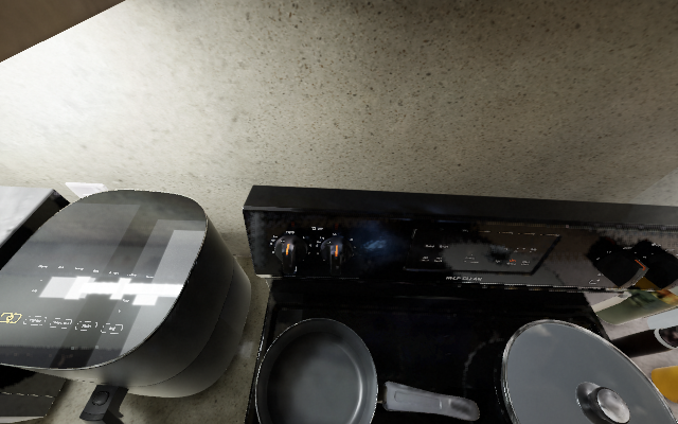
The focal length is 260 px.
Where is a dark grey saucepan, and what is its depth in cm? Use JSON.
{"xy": [292, 391], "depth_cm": 46.7}
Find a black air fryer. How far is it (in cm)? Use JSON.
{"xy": [159, 281], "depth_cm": 34.8}
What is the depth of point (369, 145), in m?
0.412
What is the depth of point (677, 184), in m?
0.464
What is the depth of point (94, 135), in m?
0.408
